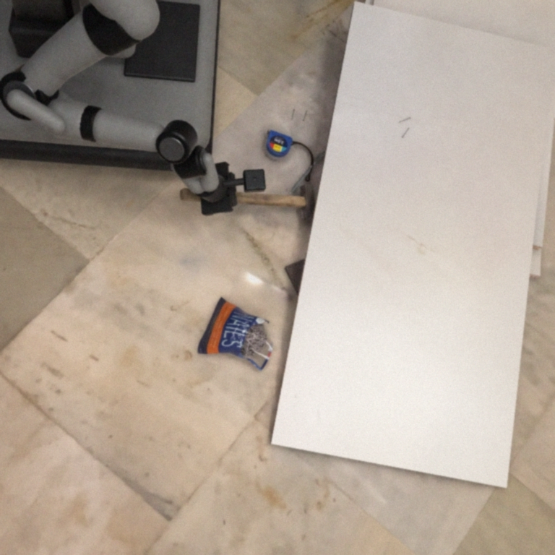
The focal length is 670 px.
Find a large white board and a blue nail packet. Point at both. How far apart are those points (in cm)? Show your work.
Large white board: at (375, 277), depth ≈ 148.2 cm
Blue nail packet: at (250, 332), depth ≈ 146.1 cm
Offset across the image ≈ 30.1 cm
Depth offset = 148.2 - 146.1 = 2.1 cm
Distance = √(offset across the image² + depth offset²) = √(30.1² + 2.1²) = 30.2 cm
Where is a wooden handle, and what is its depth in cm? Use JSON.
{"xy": [309, 200], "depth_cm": 154.3}
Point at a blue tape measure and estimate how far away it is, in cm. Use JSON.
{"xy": [281, 149], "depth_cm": 159.0}
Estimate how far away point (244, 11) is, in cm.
174.4
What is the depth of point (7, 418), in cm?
135.4
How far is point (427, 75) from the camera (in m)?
1.601
